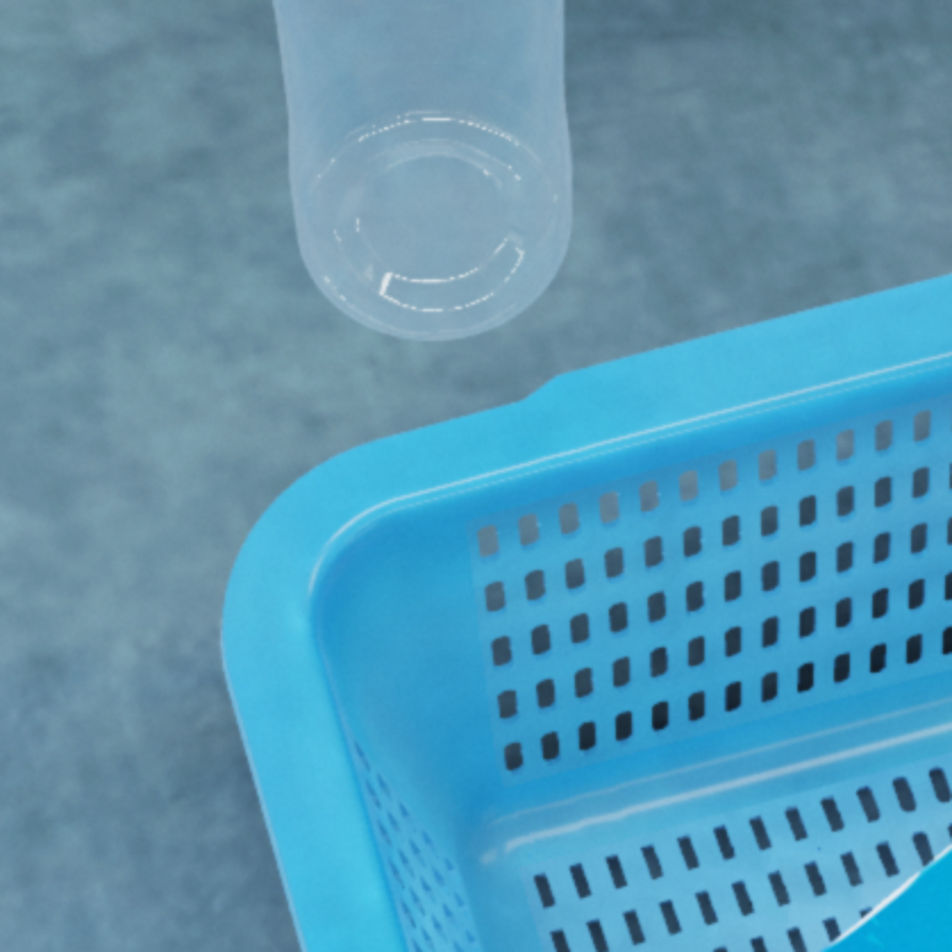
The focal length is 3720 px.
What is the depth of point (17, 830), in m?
0.742
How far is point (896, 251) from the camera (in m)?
0.799
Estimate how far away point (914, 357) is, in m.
0.668
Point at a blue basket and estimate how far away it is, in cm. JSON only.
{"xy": [341, 728], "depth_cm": 63.9}
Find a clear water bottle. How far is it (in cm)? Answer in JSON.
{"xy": [446, 121], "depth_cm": 71.3}
